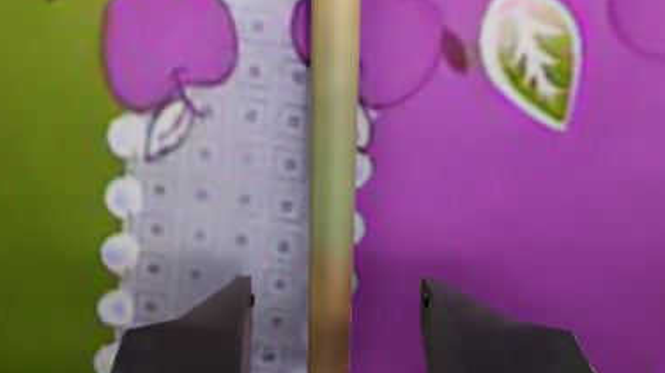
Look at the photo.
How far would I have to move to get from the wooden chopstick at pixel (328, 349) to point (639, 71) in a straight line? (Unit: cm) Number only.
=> 6
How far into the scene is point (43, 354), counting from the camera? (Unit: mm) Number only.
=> 158
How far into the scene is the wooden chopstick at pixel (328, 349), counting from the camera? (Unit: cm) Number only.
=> 15
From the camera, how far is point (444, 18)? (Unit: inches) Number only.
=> 6
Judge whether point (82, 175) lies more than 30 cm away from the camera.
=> nope
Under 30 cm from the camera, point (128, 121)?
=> yep
